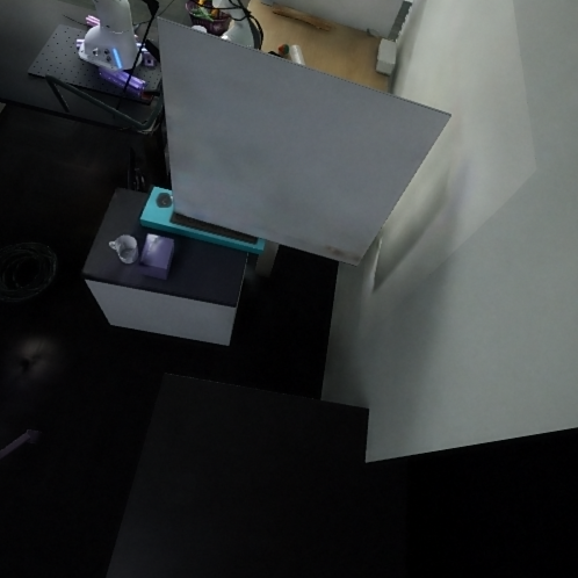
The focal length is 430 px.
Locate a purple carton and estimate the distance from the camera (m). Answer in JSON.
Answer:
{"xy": [163, 254], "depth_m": 1.510}

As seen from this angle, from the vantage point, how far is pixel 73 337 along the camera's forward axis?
1.99 meters

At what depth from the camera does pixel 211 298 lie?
1570 mm

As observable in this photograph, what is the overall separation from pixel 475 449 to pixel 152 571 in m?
1.59

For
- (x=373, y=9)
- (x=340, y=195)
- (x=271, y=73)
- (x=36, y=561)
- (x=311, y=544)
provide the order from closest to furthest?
(x=271, y=73) < (x=311, y=544) < (x=340, y=195) < (x=36, y=561) < (x=373, y=9)

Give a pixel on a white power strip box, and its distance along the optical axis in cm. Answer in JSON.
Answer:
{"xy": [388, 62], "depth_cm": 195.4}

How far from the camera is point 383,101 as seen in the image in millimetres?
1015

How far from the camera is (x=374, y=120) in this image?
1067 millimetres

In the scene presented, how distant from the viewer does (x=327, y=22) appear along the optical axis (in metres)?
2.09

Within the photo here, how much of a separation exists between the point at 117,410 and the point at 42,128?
163.0cm

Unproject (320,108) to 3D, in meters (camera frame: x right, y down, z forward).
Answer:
(0.082, -0.461, 1.074)

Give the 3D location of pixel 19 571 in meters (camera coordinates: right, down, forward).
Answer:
(-0.961, 1.006, 1.630)

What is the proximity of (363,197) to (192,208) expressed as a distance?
64.1 cm

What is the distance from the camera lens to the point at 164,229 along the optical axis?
5.363ft

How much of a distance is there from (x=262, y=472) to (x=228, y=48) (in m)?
1.09

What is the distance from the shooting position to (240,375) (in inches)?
80.33

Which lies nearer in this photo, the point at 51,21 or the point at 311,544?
the point at 311,544

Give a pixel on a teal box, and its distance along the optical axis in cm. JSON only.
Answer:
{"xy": [163, 221], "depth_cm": 161.2}

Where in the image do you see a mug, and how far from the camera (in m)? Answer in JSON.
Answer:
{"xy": [123, 246], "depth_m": 1.571}

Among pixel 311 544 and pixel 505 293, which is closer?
pixel 505 293

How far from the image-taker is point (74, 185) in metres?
2.30
